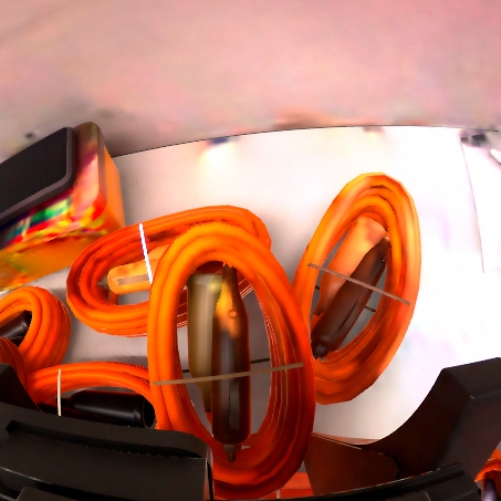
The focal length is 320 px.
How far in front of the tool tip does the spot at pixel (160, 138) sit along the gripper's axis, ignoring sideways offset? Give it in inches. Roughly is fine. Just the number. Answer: 8
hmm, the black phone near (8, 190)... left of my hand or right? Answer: left
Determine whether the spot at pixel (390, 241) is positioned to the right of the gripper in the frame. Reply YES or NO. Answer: YES.
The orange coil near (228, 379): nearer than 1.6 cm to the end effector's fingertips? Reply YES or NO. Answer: NO.
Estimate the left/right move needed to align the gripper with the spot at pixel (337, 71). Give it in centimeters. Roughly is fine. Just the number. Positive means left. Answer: -9
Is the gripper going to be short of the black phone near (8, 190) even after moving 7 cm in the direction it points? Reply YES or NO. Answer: YES.
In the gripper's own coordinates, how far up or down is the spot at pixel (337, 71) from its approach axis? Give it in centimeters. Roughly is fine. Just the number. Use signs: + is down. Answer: -21
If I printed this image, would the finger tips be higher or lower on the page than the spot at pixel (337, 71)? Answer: Lower.
